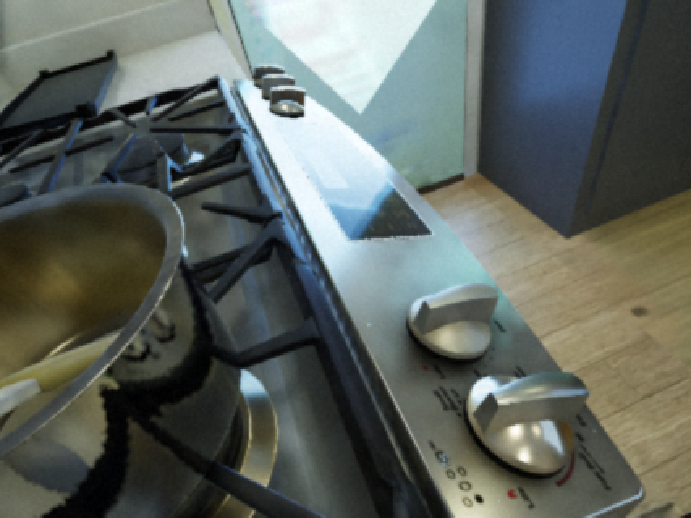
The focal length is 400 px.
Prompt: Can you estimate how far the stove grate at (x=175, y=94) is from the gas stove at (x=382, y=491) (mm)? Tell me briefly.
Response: Just about 712 millimeters.

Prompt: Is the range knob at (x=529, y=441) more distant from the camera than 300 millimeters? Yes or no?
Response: No.

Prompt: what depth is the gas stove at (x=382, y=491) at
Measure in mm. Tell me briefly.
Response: 178 millimeters.

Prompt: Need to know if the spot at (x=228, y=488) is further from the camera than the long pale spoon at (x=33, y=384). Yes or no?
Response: Yes.

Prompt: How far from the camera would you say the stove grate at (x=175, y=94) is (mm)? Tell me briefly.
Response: Somewhere near 685 millimeters.

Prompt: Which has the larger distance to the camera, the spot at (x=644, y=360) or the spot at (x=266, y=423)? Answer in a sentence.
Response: The spot at (x=644, y=360) is deeper.

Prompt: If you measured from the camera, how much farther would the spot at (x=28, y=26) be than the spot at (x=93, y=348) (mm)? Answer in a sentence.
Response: Depth difference is 922 millimeters.

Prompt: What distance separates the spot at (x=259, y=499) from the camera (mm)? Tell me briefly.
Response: Looks like 179 millimeters.

